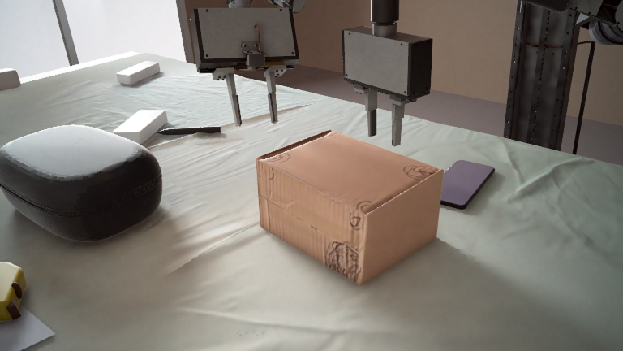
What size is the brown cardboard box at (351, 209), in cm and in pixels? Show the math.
Actual size ~ 25.1 cm
Edge pixels: (257, 176), (434, 239)
Size in pixels = sqrt((434 - 257)**2 + (239 - 176)**2) = 188 px
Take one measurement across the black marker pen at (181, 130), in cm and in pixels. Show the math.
Actual size ~ 13.7 cm
Edge pixels: (157, 132), (221, 129)
Size in pixels = sqrt((221 - 157)**2 + (132 - 129)**2) = 64 px
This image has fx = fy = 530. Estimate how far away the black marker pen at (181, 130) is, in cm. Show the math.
Distance from the camera = focal length * actual size / size in pixels = 530 * 13.7 / 64 = 113.5 cm
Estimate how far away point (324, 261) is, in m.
0.665
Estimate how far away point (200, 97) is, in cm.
134.2
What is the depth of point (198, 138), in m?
1.087
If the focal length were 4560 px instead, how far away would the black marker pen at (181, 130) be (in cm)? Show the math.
Distance from the camera = focal length * actual size / size in pixels = 4560 * 13.7 / 64 = 976.1 cm
